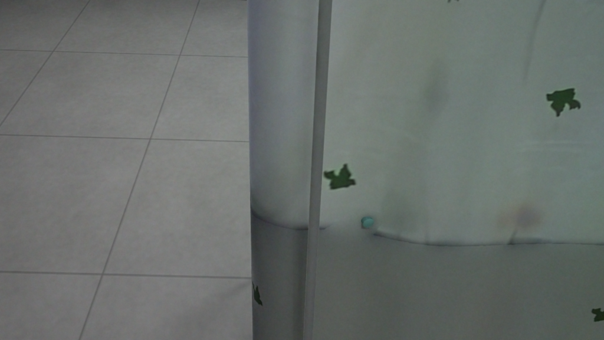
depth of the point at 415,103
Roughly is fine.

92cm.

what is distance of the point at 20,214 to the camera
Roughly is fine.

221cm.

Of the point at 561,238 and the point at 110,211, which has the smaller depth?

The point at 561,238.

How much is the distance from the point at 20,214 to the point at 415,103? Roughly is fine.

170cm.

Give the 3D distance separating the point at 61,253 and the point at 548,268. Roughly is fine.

149cm.

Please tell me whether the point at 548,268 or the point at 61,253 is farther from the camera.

The point at 61,253.

